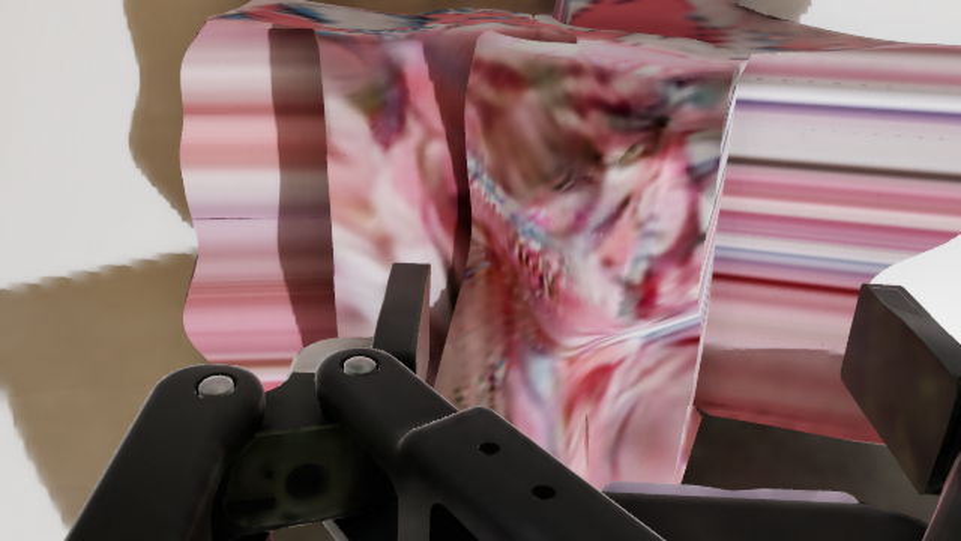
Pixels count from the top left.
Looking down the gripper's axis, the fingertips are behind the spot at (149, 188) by 13.8cm.
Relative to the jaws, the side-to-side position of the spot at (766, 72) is 4.4cm right.
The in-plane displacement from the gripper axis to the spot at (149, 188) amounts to 15.7cm left and 2.4cm down.
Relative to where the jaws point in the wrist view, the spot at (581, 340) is 1.5cm down.
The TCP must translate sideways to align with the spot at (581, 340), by 0.9cm left.
